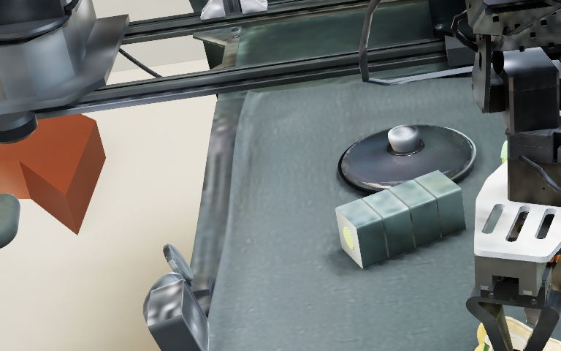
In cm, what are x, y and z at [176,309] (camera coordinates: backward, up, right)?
(-83.4, -9.1, -7.0)

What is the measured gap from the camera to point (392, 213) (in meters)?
0.923

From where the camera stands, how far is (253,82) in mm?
1254

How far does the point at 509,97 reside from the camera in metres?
0.701

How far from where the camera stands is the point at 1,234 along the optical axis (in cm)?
124.9

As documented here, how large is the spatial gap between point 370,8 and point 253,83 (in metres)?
0.547

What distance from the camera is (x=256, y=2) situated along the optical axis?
1.386 m

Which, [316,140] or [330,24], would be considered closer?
[316,140]

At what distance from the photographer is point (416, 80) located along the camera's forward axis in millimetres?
747

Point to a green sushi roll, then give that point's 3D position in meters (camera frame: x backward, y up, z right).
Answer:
(426, 202), at (-0.930, -0.020, 0.110)

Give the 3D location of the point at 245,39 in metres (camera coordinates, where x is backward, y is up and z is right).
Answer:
(-1.375, 0.152, -0.039)

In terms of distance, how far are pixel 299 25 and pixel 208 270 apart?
19.16 inches

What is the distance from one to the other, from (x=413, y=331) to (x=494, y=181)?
14.8 centimetres

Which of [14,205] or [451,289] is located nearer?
[451,289]

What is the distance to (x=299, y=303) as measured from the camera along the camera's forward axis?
35.72 inches

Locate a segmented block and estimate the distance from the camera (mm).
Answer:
[366,221], 919 mm

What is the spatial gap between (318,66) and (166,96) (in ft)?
0.521

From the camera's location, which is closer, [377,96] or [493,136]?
[493,136]

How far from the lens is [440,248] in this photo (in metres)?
0.939
